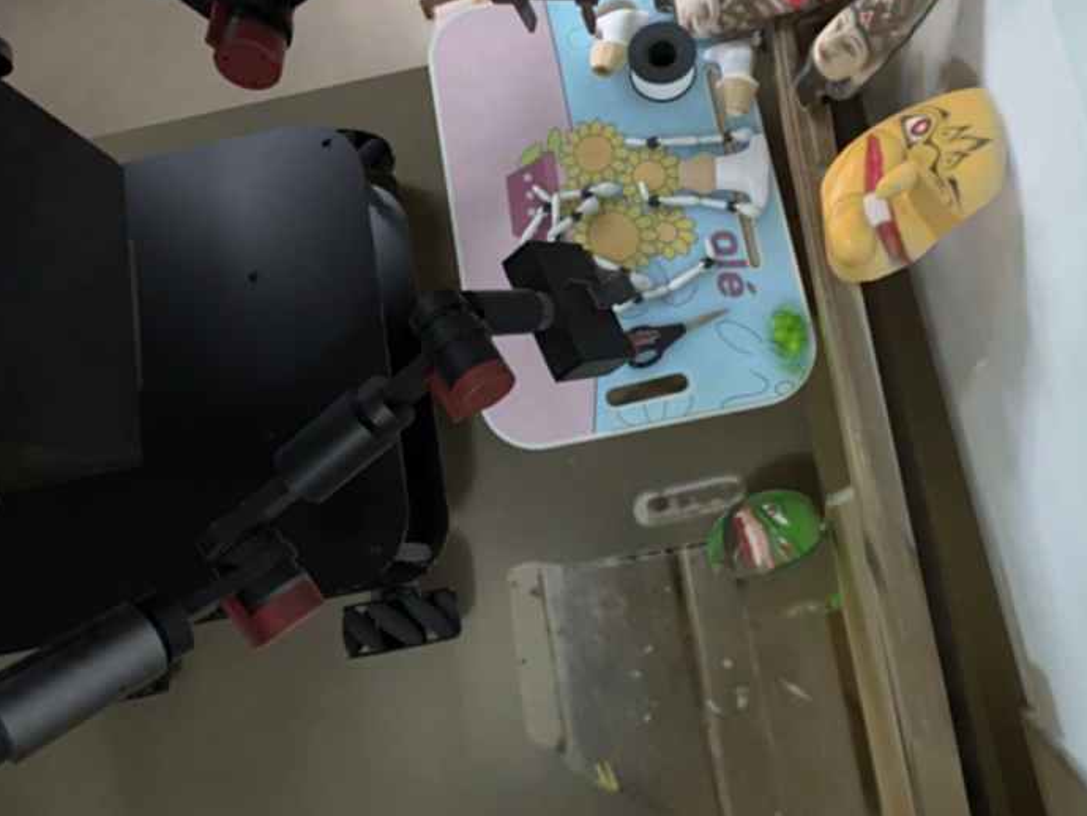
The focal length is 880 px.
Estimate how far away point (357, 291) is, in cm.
100.8
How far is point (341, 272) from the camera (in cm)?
101.5
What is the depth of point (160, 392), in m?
1.004
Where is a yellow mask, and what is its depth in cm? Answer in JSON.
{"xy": [955, 136], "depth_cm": 87.3}
